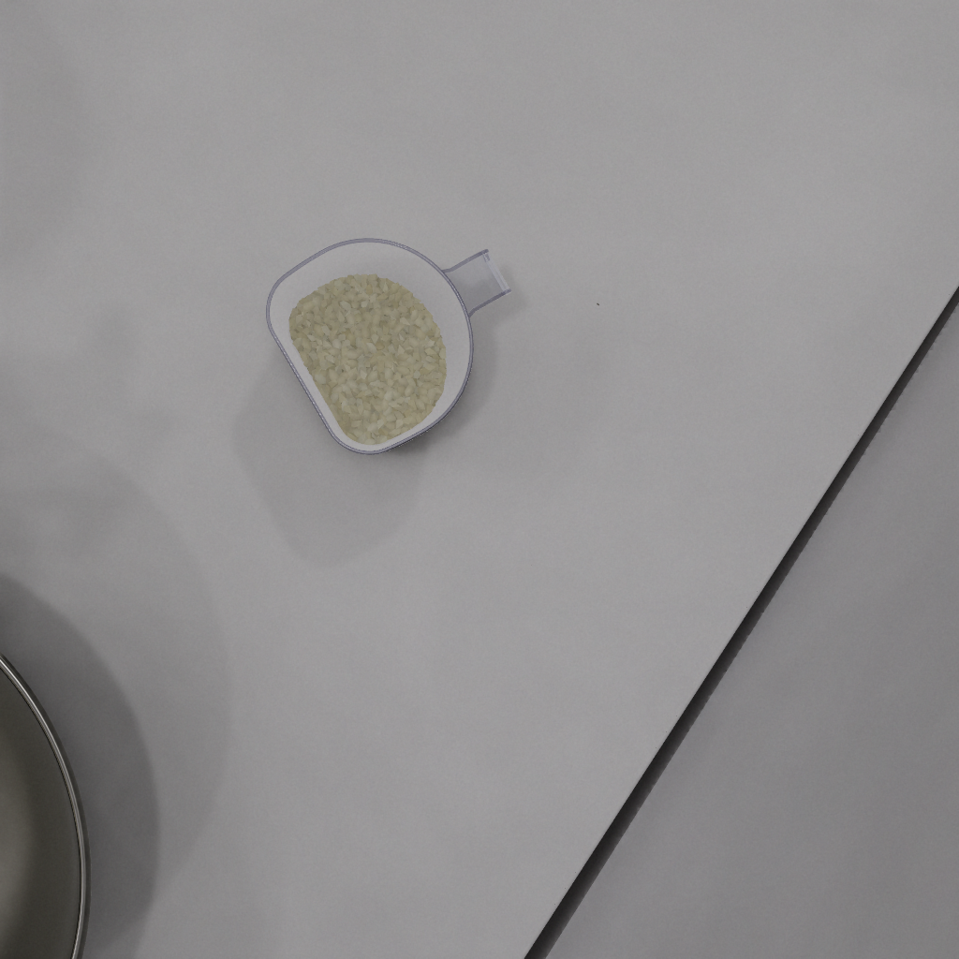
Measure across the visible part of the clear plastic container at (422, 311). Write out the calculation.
Physical size ~ 7.8 cm
Edges: (300, 383), (498, 268)
Size in pixels = sqrt((498 - 300)**2 + (383 - 268)**2) = 229 px
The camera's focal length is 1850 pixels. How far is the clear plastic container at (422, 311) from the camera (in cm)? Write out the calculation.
Depth = focal length * physical size / size in pixels = 1850 * 7.8 / 229 = 63.0 cm
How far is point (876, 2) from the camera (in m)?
0.715
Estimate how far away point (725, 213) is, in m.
0.709
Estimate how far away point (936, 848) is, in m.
0.439
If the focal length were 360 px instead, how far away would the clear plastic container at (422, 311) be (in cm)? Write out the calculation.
Depth = focal length * physical size / size in pixels = 360 * 7.8 / 229 = 12.3 cm
